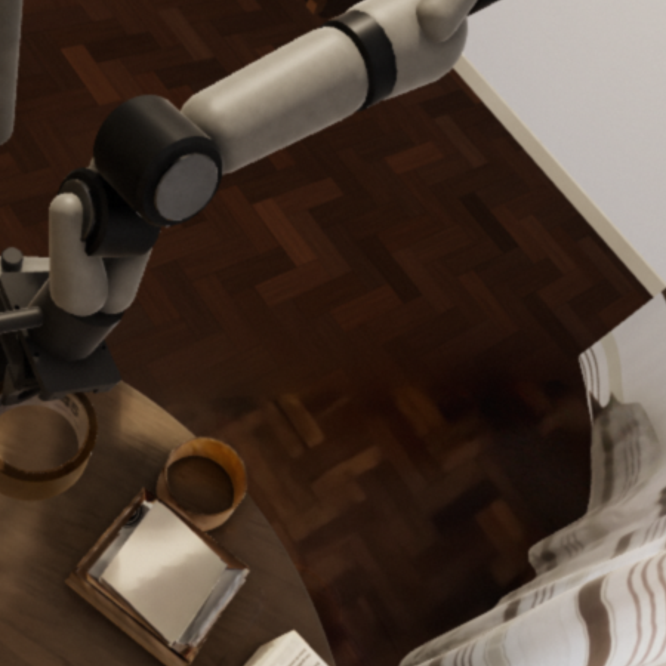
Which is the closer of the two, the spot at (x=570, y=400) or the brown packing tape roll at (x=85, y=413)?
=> brown packing tape roll at (x=85, y=413)
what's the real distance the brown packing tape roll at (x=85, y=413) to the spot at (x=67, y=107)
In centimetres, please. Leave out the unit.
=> 154
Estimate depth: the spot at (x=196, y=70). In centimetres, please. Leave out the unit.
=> 217
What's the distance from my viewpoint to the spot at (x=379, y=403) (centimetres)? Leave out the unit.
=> 185
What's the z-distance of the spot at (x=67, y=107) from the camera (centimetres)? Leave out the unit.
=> 193
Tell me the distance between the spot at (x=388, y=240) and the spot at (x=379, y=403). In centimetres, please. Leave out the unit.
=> 50
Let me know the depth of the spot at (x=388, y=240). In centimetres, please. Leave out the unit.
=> 213
